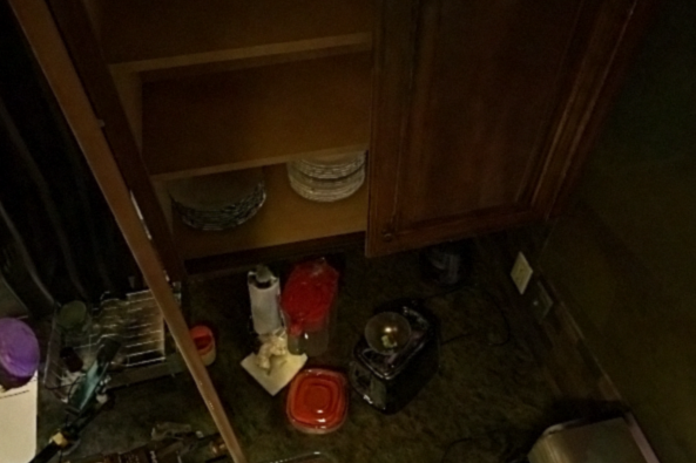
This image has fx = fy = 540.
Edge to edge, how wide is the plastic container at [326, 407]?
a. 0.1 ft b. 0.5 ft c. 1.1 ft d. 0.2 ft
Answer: b
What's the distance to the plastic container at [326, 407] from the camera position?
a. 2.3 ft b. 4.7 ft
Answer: b
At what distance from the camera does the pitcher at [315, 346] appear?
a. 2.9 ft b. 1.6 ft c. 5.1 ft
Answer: c
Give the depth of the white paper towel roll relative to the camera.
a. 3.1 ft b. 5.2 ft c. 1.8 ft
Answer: b
